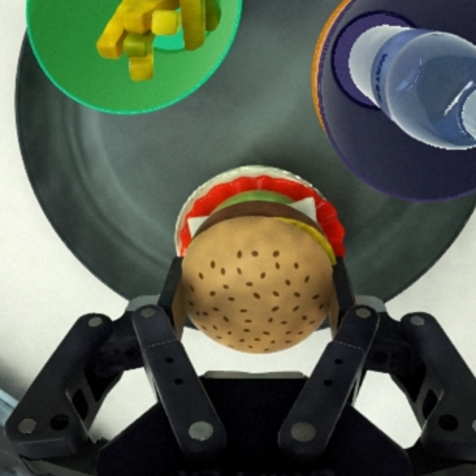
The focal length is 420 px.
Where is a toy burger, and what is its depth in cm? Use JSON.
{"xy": [263, 229], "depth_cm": 15.8}
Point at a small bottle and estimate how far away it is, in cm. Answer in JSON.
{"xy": [437, 96], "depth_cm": 10.2}
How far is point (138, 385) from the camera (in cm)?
32.4
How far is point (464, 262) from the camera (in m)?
0.269
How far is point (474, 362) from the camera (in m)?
0.315
